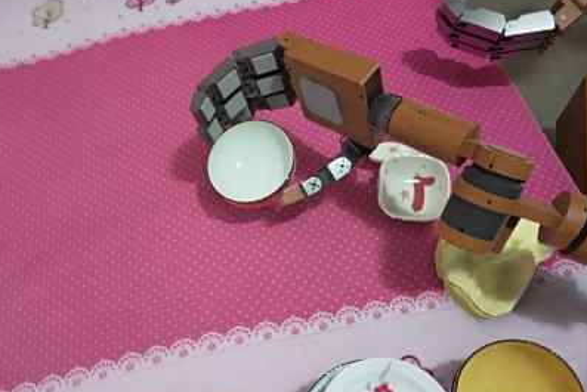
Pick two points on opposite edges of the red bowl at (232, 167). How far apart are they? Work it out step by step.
Physical size ≈ 13.2 cm
Opposite edges: (207, 163), (295, 163)
Size in the image = 295 - 207 = 88 px
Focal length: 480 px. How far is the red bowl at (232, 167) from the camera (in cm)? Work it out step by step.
Depth = focal length × physical size / size in the image = 480 × 13.2 / 88 = 72.0 cm
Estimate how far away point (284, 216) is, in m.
0.758
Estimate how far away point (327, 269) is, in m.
0.712
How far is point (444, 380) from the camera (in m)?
0.631
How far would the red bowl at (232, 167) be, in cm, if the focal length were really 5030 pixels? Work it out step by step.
Depth = focal length × physical size / size in the image = 5030 × 13.2 / 88 = 754.5 cm
